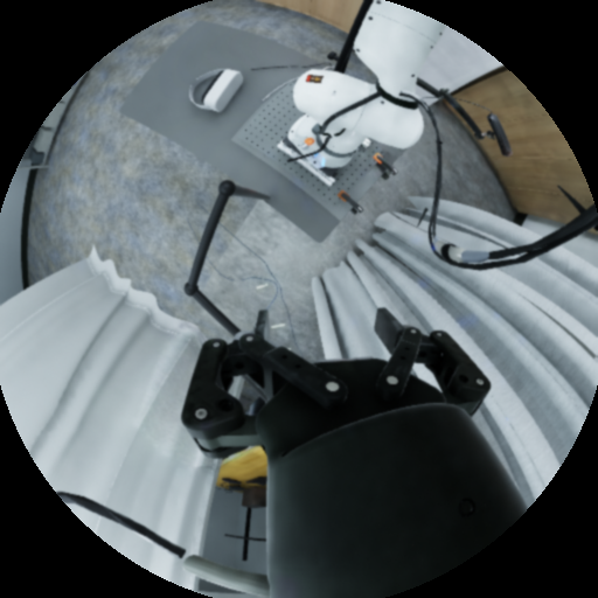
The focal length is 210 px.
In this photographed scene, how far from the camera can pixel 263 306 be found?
5.757 ft

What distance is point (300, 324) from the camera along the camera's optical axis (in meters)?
1.829

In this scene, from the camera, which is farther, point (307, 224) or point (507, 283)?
point (307, 224)

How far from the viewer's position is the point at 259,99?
54.1cm

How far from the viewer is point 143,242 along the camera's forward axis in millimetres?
1485

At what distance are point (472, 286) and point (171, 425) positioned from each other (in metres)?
1.915

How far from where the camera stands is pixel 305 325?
183.4 cm

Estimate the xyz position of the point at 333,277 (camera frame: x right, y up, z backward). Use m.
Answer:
(0.241, 0.151, -1.479)

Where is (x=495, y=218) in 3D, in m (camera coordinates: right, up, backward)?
(0.815, 0.331, -0.576)

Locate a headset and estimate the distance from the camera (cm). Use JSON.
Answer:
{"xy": [221, 92], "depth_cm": 45.5}

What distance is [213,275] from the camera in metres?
1.632

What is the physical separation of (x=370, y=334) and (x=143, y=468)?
1569 millimetres

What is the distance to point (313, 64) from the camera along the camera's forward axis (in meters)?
0.467

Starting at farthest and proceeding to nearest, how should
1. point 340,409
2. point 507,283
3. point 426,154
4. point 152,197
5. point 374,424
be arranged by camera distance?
point 152,197 > point 426,154 > point 507,283 > point 340,409 > point 374,424

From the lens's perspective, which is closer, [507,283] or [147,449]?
[507,283]

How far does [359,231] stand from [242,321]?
3.982 ft

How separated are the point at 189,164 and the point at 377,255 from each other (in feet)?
4.889

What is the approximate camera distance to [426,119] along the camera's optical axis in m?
1.073
